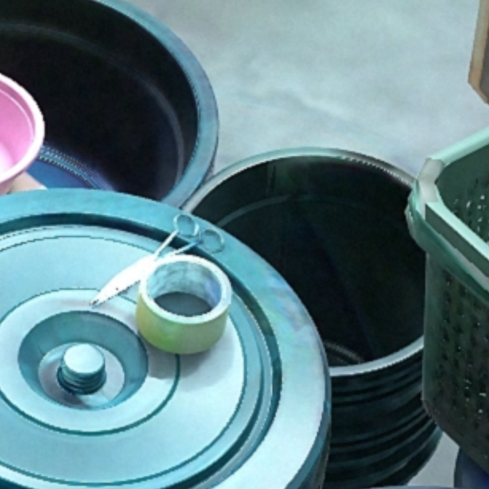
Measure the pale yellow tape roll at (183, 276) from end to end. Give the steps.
Physical size ≈ 10.7 cm
Edge pixels: (173, 353), (192, 254)
Apparent size = √((192 − 173)² + (353 − 254)²) = 101 px
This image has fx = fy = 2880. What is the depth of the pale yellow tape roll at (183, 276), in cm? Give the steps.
Depth = focal length × physical size ÷ apparent size = 2880 × 10.7 ÷ 101 = 305.1 cm
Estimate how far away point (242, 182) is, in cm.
339.2
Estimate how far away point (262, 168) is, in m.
3.39
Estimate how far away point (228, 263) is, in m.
3.03
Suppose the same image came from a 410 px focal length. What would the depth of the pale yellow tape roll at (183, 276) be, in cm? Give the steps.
Depth = focal length × physical size ÷ apparent size = 410 × 10.7 ÷ 101 = 43.4 cm
